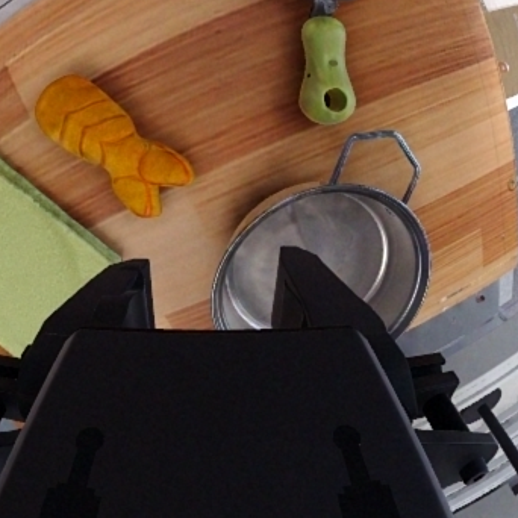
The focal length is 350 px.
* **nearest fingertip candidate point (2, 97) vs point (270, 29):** Point (270, 29)
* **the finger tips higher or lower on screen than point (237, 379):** Higher
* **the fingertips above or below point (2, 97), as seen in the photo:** Below
